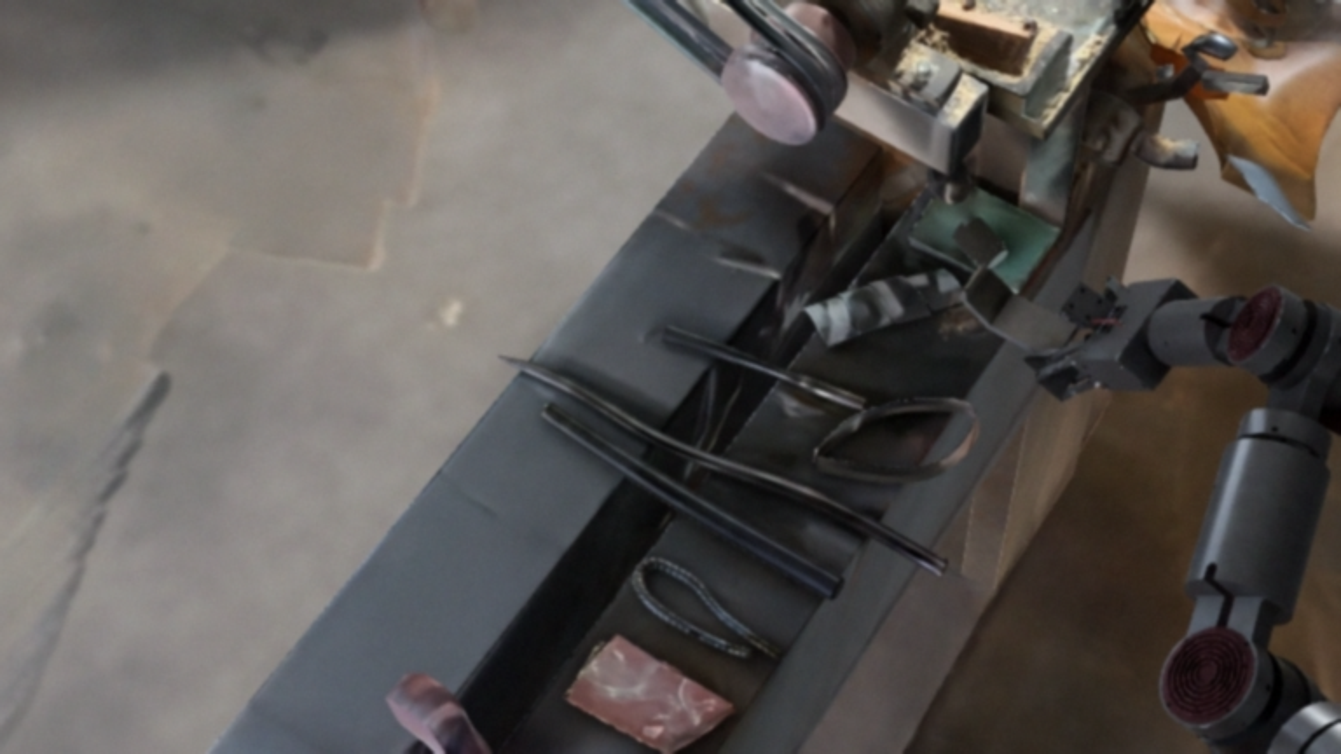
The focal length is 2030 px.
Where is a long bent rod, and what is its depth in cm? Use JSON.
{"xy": [535, 369], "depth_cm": 189.3}
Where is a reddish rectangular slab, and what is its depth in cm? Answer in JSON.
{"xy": [643, 714], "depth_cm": 170.9}
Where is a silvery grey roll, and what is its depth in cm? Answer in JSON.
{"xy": [929, 287], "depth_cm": 188.9}
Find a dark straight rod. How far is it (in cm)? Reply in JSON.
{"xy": [816, 580], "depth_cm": 176.0}
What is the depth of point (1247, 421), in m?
1.40
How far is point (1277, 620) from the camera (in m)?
1.36
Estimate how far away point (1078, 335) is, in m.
2.26
